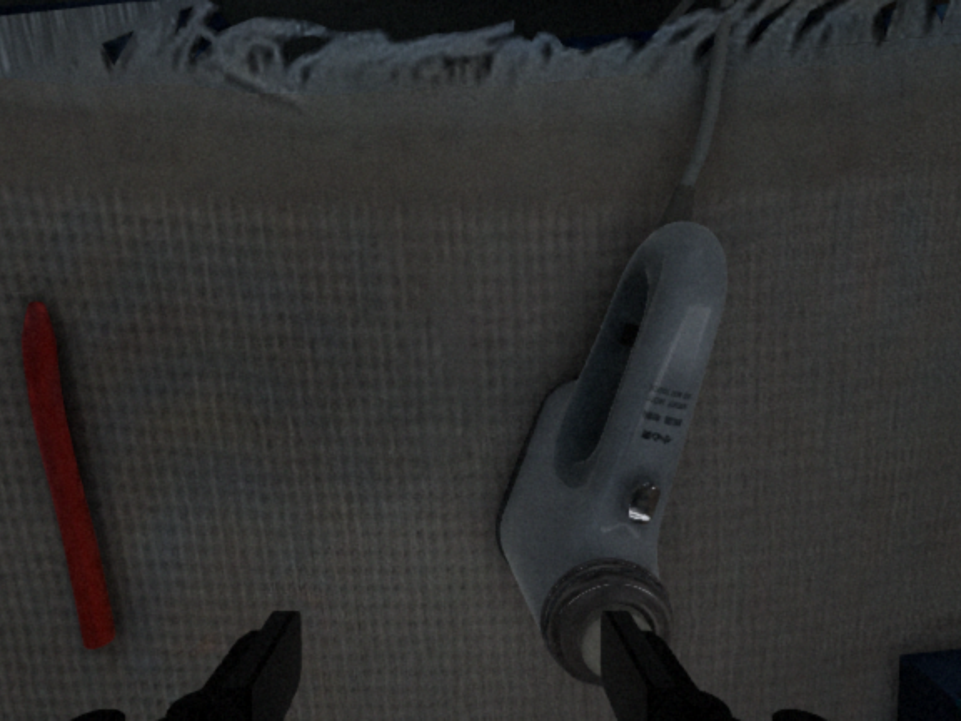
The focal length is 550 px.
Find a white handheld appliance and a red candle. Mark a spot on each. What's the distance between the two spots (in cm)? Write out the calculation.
White handheld appliance: at (586, 504), depth ≈ 24.1 cm
Red candle: at (39, 391), depth ≈ 28.9 cm
Offset in the image plane ≈ 28.1 cm
Depth offset = 28.9 - 24.1 = 4.8 cm
Total distance = √(offset in the image plane² + depth offset²) = √(28.1² + 4.8²) = 28.5 cm
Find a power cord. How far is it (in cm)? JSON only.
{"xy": [713, 85], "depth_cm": 26.5}
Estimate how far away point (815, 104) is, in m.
0.29
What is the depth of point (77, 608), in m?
0.31
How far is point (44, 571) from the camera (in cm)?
32.2
